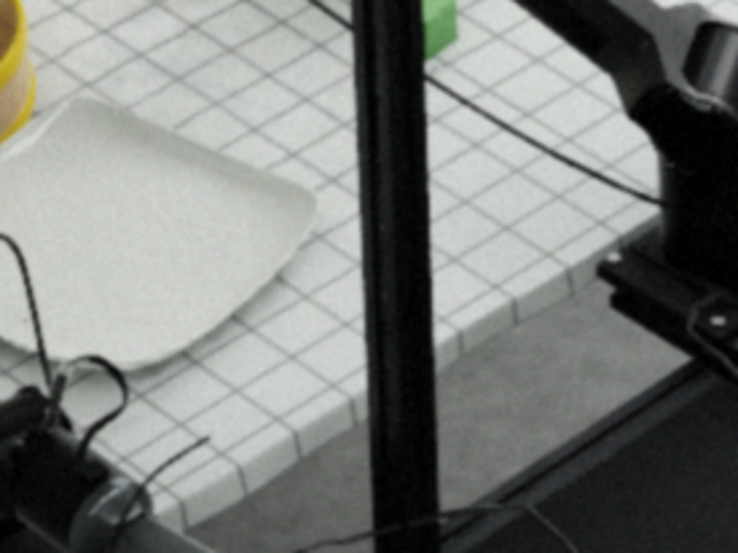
- Looking at this photo, is pixel (237, 293) farther from the camera than pixel (658, 361)?
1: Yes
2: No
- 2: No
- Looking at this photo, is pixel (411, 143) farther from the camera than pixel (465, 76)?
1: No
2: Yes
- 1: No
- How much distance lies between pixel (411, 143) and pixel (682, 57), point to point?
1: 32 cm
2: 17 cm
3: 9 cm
- 1: 32 cm
- Depth estimate for pixel (548, 103), please.
1: 206 cm
2: 383 cm
- 2: 383 cm
- Could you estimate how far pixel (562, 514) is from the camera?
1: 356 cm
2: 169 cm
- 1: 356 cm
